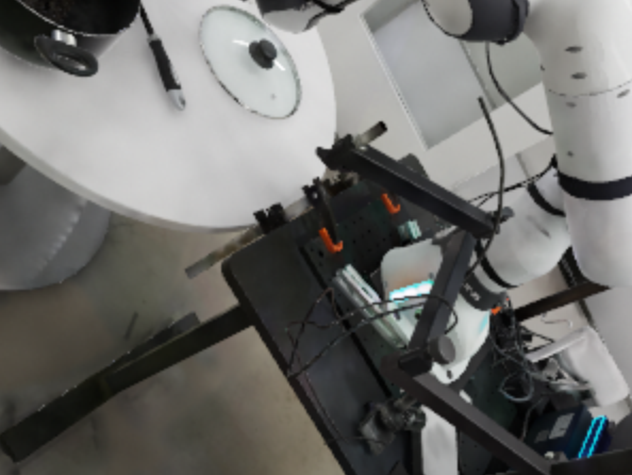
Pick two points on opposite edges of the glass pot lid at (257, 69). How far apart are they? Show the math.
True size ≈ 24.7 cm
Edge pixels: (203, 15), (297, 109)
Apparent size = √((297 - 203)² + (109 - 15)²) = 133 px
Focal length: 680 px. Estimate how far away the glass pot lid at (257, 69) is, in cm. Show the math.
Depth = focal length · true size / apparent size = 680 · 24.7 / 133 = 126.3 cm
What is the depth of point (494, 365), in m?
1.197
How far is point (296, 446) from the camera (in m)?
2.030
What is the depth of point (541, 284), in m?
2.586
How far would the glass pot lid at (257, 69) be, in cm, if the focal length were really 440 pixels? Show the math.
Depth = focal length · true size / apparent size = 440 · 24.7 / 133 = 81.7 cm
